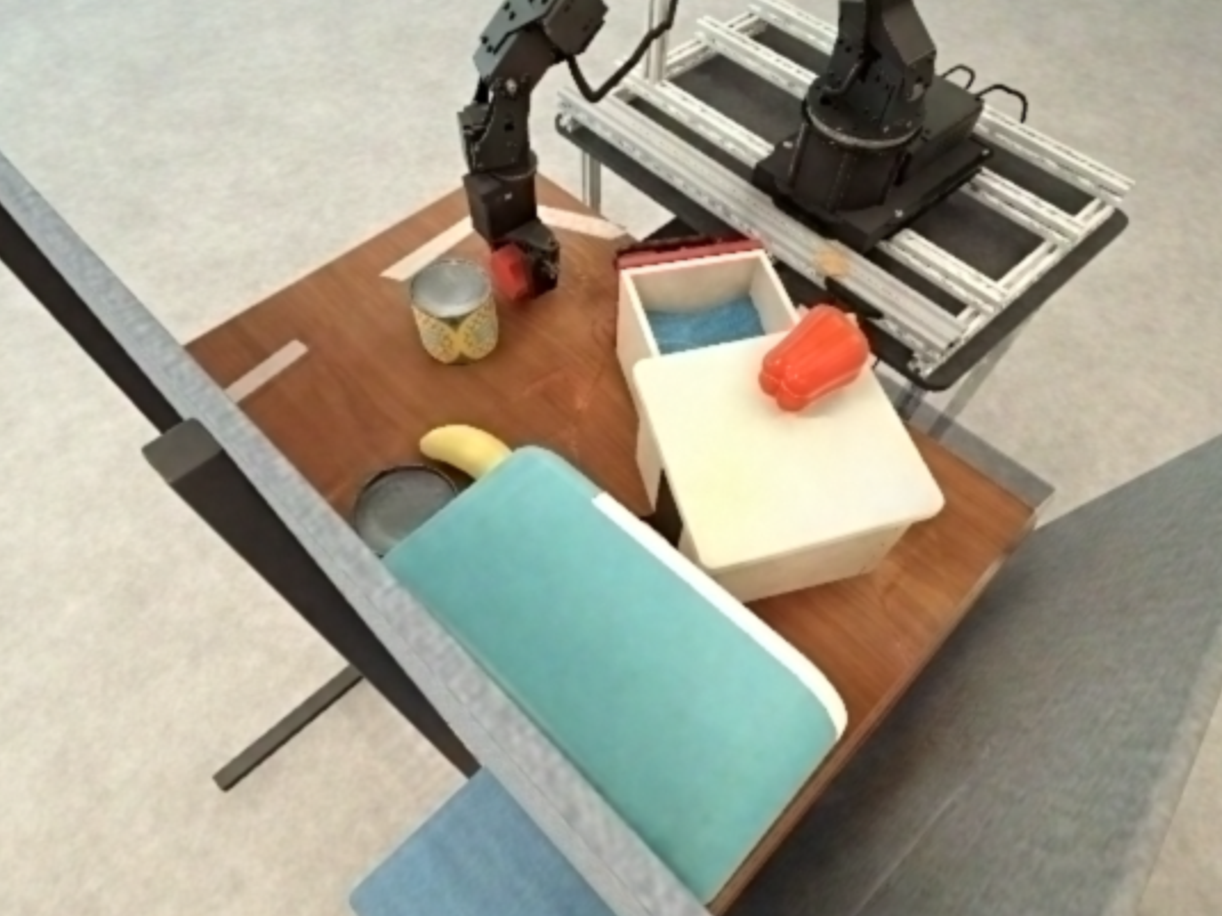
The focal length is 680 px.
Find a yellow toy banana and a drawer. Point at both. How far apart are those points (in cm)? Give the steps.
Yellow toy banana: pixel (471, 460), depth ≈ 49.6 cm
Drawer: pixel (649, 282), depth ≈ 51.2 cm
Difference in the image plane ≈ 18.8 cm
Depth difference = 51.2 − 49.6 = 1.6 cm
Distance = √(difference in the image plane² + depth difference²) = √(18.8² + 1.6²) = 18.9 cm
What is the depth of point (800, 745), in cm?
28.9
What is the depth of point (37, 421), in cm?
135.9
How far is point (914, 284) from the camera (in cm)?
66.1
